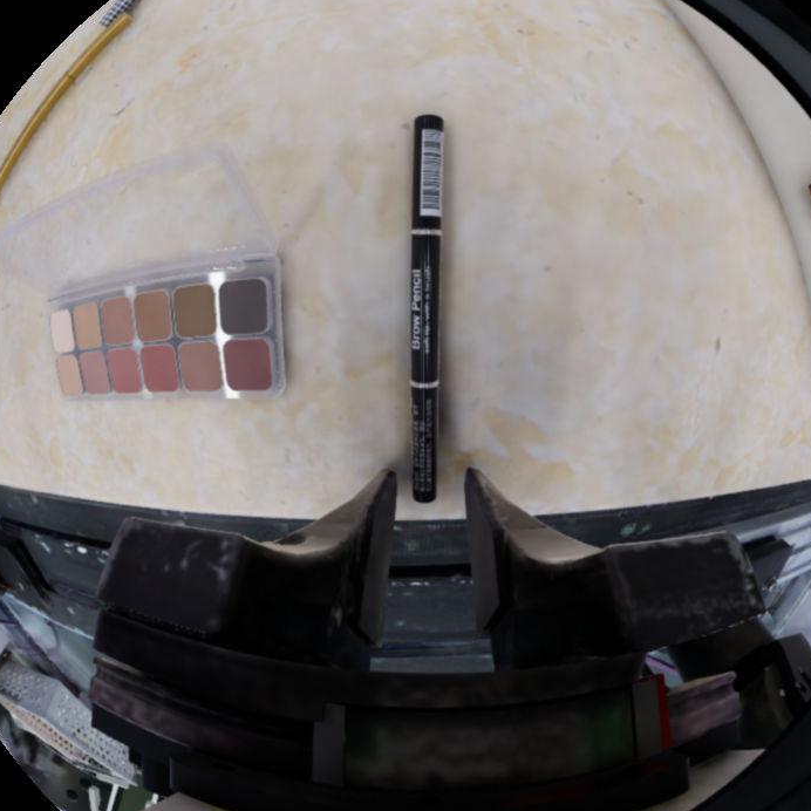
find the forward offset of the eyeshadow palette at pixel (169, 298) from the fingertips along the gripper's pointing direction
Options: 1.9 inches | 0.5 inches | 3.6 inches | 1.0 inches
1.0 inches

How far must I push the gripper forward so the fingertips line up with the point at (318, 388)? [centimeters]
1.8 centimeters.

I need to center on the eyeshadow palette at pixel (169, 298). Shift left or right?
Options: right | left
left

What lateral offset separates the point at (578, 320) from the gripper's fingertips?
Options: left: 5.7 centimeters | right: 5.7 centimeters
right: 5.7 centimeters

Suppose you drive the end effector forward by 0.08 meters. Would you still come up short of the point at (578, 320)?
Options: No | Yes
No

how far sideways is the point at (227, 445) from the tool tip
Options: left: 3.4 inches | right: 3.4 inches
left: 3.4 inches

